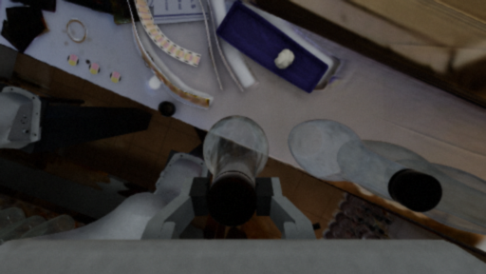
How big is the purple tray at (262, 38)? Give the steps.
Physical size ≈ 22.5 cm
Opposite edges: (225, 16), (319, 80)
Size in pixels = √((319 − 225)² + (80 − 16)²) = 114 px
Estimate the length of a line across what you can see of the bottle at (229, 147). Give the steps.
Physical size ≈ 8.2 cm
Opposite edges: (203, 146), (268, 150)
Size in pixels = √((268 − 203)² + (150 − 146)²) = 65 px
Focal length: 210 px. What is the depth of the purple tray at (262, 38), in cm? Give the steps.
Depth = focal length × physical size ÷ size in pixels = 210 × 22.5 ÷ 114 = 41.4 cm
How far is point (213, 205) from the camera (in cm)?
12.0
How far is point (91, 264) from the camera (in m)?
0.079
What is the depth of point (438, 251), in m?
0.082
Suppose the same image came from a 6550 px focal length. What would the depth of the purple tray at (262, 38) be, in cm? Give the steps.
Depth = focal length × physical size ÷ size in pixels = 6550 × 22.5 ÷ 114 = 1292.8 cm
